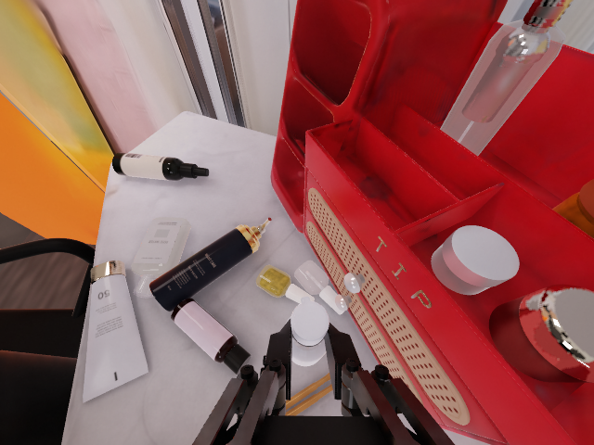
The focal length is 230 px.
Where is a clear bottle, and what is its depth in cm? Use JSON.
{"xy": [522, 43], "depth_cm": 13.7}
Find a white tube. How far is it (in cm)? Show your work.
Pixel: (109, 359)
Edge pixels: (88, 337), (141, 342)
Size in the image = sqrt((141 - 88)^2 + (342 - 337)^2) = 53 px
Physical size ≈ 5.8 cm
Depth = focal length * physical size / size in the image = 230 * 5.8 / 53 = 25.2 cm
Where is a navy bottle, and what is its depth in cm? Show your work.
Pixel: (182, 279)
Edge pixels: (191, 255), (211, 283)
Size in the image = sqrt((211 - 191)^2 + (283 - 255)^2) = 34 px
Physical size ≈ 4.2 cm
Depth = focal length * physical size / size in the image = 230 * 4.2 / 34 = 28.4 cm
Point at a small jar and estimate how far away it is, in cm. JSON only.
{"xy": [510, 339], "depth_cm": 11.9}
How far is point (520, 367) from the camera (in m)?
0.12
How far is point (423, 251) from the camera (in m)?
0.16
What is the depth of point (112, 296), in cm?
27.4
